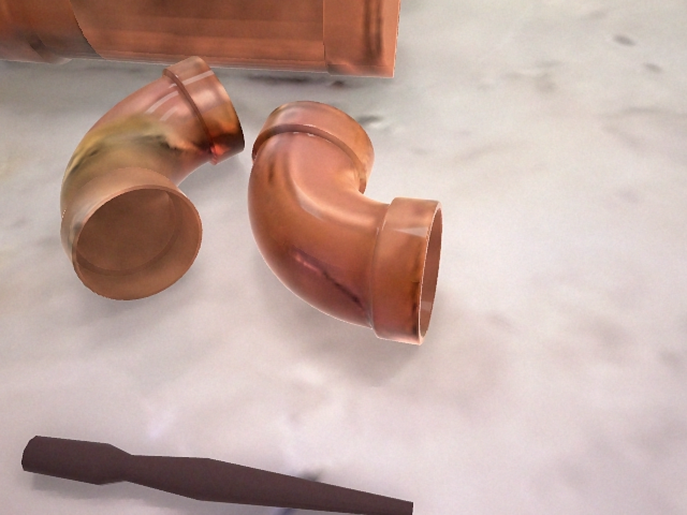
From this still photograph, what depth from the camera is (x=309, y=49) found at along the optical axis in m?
0.401

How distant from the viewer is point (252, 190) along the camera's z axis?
0.290 meters

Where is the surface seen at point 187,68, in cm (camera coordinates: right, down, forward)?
(-8.9, -10.8, 33.6)

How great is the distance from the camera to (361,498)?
218 millimetres

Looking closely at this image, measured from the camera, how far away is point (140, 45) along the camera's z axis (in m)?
0.411

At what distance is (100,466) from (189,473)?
3.5cm

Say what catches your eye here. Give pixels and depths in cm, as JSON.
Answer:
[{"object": "orange pipe elbow", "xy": [121, 155], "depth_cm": 29.2}]

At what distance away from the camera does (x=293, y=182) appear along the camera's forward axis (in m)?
0.274

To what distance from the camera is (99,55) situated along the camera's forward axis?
430 mm

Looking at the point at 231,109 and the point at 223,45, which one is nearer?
the point at 231,109

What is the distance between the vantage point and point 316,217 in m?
0.259

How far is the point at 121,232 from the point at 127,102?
72 mm

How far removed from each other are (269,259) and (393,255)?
66 millimetres

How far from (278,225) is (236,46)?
193mm

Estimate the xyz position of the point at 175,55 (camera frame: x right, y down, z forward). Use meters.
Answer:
(-0.119, -0.144, 0.418)

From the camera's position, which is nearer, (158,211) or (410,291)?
(410,291)

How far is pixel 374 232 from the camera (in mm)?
248

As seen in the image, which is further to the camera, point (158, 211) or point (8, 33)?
point (8, 33)
